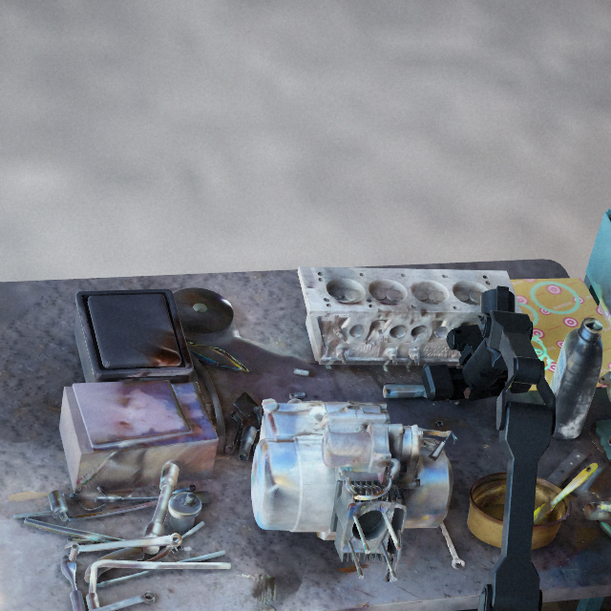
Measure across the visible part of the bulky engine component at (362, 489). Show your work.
Real size: about 30.7 cm
Edge pixels: (251, 475), (450, 500)
Apparent size = sqrt((450 - 251)^2 + (500 - 475)^2) = 201 px
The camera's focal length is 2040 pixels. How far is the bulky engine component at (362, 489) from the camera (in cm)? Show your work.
Distance from the camera = focal length * real size / apparent size = 2040 * 30.7 / 201 = 311.6 cm
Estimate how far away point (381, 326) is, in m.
3.496
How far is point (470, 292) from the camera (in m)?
3.555
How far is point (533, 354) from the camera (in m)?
3.118
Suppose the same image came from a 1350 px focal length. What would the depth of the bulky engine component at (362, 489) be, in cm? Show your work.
Distance from the camera = focal length * real size / apparent size = 1350 * 30.7 / 201 = 206.2 cm
